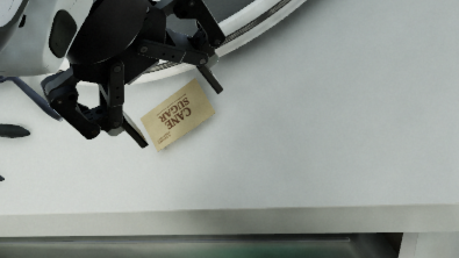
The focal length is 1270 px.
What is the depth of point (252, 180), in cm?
101.2
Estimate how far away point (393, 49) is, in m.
1.018
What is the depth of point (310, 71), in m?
1.050
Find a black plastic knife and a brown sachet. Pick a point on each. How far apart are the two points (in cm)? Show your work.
Black plastic knife: pixel (12, 128), depth ≈ 119.5 cm
Brown sachet: pixel (177, 107), depth ≈ 109.5 cm
Offset across the image ≈ 15.5 cm
Depth offset = 119.5 − 109.5 = 10.0 cm
Straight-line distance = √(offset across the image² + depth offset²) = √(15.5² + 10.0²) = 18.4 cm
